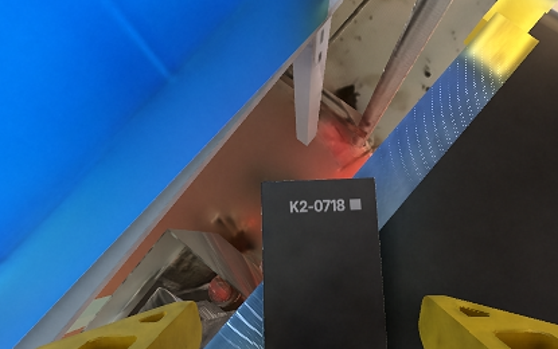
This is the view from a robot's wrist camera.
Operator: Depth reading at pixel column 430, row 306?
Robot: About 7.9 centimeters from the camera.
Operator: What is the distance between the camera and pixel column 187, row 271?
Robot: It's 67.5 centimeters away.
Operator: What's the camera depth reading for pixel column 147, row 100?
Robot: The depth is 22.4 centimeters.
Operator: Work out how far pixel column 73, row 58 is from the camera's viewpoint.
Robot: Approximately 16.3 centimeters.
